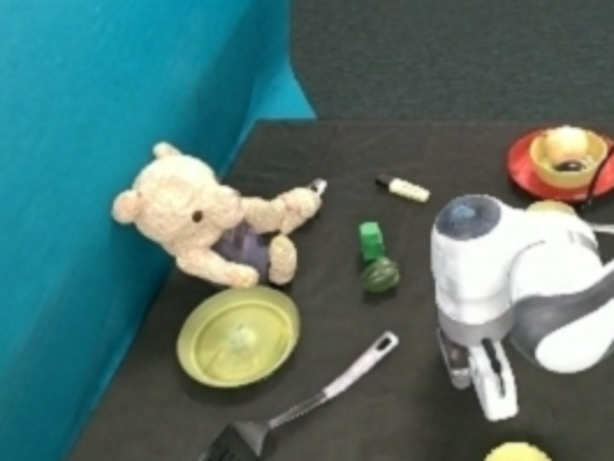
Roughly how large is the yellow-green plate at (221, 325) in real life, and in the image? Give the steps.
Actual size: about 19.0 cm
Edge pixels: (181, 365), (296, 308)
Apparent size = sqrt((296 - 181)^2 + (365 - 308)^2) = 128 px
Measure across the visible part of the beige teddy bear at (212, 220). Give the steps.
Actual size: about 26.4 cm
Edge pixels: (115, 198), (287, 237)
Apparent size = sqrt((287 - 115)^2 + (237 - 198)^2) = 176 px
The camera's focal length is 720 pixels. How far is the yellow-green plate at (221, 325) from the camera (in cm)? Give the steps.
Distance = focal length * actual size / apparent size = 720 * 19.0 / 128 = 106.9 cm
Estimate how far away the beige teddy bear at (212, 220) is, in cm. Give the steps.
Distance = focal length * actual size / apparent size = 720 * 26.4 / 176 = 108.0 cm
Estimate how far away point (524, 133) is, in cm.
132.1
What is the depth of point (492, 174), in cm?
125.4
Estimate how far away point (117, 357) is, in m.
1.158
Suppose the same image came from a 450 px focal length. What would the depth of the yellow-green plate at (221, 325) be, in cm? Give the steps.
Distance = focal length * actual size / apparent size = 450 * 19.0 / 128 = 66.8 cm
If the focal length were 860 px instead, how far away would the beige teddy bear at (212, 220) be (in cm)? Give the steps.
Distance = focal length * actual size / apparent size = 860 * 26.4 / 176 = 129.0 cm
